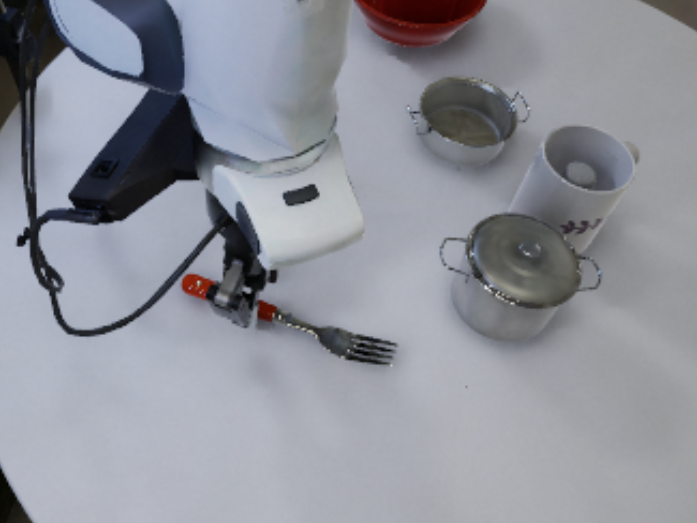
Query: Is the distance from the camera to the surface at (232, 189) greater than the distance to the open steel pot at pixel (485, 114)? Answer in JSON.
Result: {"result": false}
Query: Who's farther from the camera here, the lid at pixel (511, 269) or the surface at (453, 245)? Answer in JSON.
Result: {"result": "surface at (453, 245)"}
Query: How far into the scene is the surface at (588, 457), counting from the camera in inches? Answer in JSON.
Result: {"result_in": 23}
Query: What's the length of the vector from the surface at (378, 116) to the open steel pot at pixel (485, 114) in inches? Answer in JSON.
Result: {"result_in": 5}
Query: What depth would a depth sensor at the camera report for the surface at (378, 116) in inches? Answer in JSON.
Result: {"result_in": 31}
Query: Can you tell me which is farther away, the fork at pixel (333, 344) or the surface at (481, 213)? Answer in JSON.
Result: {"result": "surface at (481, 213)"}
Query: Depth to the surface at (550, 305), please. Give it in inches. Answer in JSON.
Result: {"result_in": 23}
